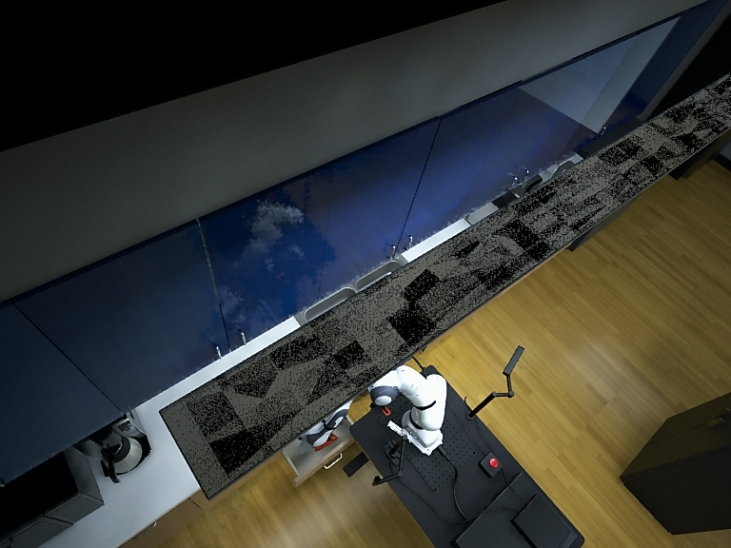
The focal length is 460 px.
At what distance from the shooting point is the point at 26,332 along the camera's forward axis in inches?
42.81

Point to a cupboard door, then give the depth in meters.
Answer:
(545, 159), 2.672 meters

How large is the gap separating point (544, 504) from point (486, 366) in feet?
5.020

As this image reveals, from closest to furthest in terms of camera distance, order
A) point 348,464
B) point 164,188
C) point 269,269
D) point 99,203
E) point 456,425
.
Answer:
point 99,203, point 164,188, point 269,269, point 456,425, point 348,464

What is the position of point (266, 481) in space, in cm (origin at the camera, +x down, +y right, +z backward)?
(132.9, -63.6, -293.1)

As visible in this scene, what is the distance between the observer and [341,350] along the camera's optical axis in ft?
2.199

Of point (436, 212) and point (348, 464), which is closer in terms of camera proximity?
point (436, 212)

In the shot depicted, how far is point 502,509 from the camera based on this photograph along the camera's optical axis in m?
2.134

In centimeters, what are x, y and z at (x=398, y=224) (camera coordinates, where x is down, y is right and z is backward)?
(-21.9, 14.4, -200.6)

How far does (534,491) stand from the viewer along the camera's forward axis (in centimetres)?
219.8

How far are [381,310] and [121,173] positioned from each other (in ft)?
2.100

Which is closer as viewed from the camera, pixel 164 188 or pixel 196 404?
pixel 196 404

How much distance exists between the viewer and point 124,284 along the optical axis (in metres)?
1.184

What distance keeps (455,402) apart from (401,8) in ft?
6.313

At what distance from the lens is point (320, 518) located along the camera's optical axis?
286.4 cm

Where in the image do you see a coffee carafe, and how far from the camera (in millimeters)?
[126, 450], 1992 millimeters

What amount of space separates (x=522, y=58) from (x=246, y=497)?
281.6cm

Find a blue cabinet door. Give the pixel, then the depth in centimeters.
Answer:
(354, 237), 182.9 centimeters

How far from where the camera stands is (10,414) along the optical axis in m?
1.274

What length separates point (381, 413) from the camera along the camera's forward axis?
2383 millimetres
